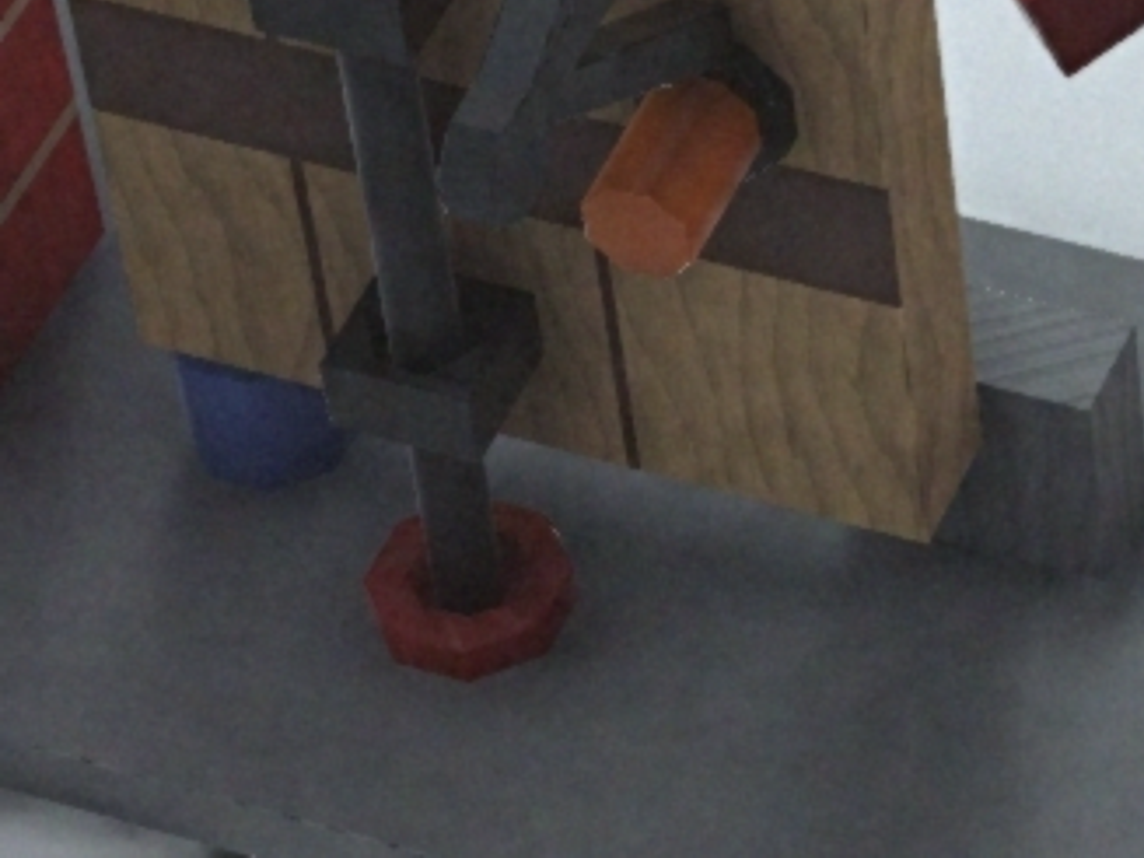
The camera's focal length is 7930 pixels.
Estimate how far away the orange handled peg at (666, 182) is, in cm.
80.1
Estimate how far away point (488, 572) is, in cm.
87.8
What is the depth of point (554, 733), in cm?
87.1
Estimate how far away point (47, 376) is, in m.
0.913
